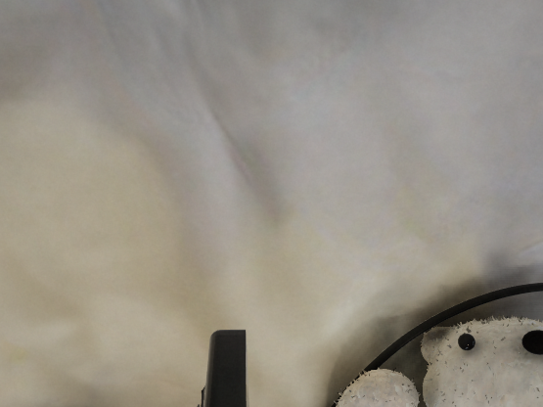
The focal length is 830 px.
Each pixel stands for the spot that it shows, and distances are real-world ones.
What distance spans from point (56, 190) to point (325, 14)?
4.36 inches

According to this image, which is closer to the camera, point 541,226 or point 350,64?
point 350,64

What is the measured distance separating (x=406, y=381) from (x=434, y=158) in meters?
0.086

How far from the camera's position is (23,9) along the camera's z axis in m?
0.264

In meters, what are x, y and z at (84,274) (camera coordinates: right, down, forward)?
(-0.067, 0.025, 0.293)

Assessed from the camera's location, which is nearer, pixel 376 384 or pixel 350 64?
pixel 350 64

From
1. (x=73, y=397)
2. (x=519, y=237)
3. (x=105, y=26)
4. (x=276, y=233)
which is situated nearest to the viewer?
(x=105, y=26)

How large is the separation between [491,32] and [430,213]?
71 mm

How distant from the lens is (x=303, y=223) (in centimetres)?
29.6

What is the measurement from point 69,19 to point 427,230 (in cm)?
15.3

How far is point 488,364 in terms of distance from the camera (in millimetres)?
303

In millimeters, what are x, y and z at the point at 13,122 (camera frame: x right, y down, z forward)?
(-85, -27, 271)

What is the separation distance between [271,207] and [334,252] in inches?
1.19

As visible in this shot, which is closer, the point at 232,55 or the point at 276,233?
the point at 232,55

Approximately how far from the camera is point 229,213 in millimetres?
294

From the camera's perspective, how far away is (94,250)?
29.3 centimetres

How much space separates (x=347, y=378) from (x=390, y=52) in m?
0.137

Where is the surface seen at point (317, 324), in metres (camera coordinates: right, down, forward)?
(0.018, 0.046, 0.315)

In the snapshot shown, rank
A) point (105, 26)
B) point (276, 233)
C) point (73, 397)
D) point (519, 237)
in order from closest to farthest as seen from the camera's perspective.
1. point (105, 26)
2. point (276, 233)
3. point (73, 397)
4. point (519, 237)

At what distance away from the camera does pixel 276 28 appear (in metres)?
0.278

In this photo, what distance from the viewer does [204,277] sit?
0.993ft

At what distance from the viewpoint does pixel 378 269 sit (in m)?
0.316

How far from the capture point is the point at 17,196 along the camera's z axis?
0.280 meters
